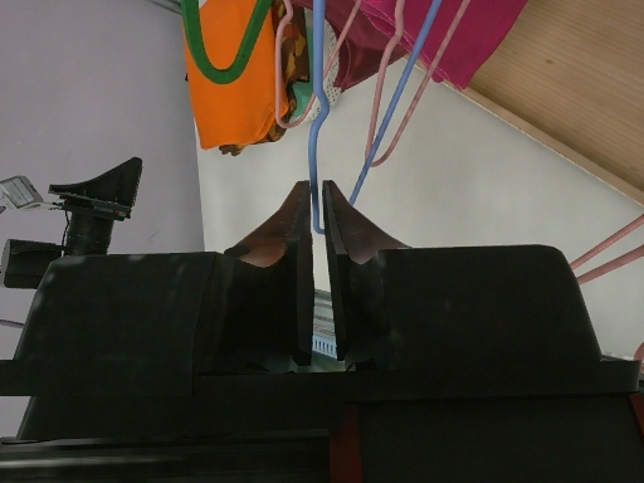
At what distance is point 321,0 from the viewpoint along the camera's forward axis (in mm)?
92

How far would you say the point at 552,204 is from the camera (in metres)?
0.45

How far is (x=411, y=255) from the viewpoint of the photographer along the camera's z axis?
0.114 ft

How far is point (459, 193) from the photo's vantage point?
1.709 ft

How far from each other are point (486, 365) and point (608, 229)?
20.85 inches

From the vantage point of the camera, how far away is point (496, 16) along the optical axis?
0.31 metres

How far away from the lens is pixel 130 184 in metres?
0.50

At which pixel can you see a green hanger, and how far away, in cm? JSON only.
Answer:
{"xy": [224, 77], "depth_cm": 25.1}

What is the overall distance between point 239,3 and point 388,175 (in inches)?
14.85

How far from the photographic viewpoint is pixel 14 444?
35 millimetres

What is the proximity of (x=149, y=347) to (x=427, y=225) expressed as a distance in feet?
1.86

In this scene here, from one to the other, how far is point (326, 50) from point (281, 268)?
55.8 cm

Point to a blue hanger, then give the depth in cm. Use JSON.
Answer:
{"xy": [318, 16], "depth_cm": 9.5}

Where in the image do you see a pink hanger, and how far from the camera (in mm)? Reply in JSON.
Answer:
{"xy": [289, 14], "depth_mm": 184}

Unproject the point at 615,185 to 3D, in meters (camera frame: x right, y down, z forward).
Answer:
(0.340, -0.065, 0.376)

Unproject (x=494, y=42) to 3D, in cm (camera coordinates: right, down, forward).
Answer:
(18.1, -20.8, 34.0)

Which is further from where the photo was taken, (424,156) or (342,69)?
(424,156)

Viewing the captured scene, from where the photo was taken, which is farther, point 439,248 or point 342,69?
point 342,69

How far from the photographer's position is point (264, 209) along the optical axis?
78.6 cm

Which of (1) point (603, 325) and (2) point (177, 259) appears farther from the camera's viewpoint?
(1) point (603, 325)
